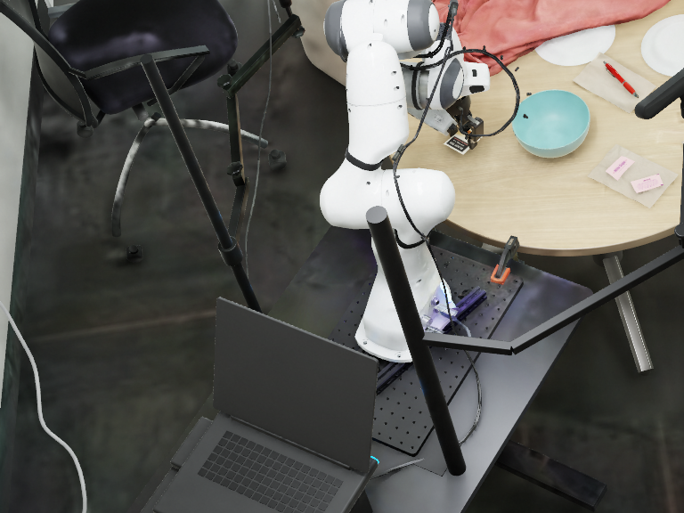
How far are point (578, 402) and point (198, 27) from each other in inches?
55.66

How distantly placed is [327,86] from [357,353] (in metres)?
2.10

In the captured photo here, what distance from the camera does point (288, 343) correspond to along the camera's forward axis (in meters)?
3.33

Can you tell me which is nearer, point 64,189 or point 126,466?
point 126,466

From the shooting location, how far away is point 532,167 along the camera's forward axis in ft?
12.99

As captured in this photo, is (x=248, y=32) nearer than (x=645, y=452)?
No

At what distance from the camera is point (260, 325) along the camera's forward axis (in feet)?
10.98

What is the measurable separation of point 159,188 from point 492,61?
134.6 cm

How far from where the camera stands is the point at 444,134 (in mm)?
3829

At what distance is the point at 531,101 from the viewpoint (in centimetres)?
400.3

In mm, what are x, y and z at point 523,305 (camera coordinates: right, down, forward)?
(368, 101, 3672)

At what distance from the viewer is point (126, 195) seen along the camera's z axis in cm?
514.6

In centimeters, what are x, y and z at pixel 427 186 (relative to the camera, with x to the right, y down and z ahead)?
(16.0, -13.0, 335.9)

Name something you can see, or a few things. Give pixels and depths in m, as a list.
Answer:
- pink packet (638, 186): 3.856 m
- teal bowl (560, 121): 4.014 m
- white plate (552, 50): 4.143 m
- laptop (314, 443): 3.384 m

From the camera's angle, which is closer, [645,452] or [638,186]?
[638,186]

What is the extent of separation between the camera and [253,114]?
17.161 feet

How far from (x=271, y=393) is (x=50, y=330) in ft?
5.41

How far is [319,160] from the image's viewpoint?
16.634ft
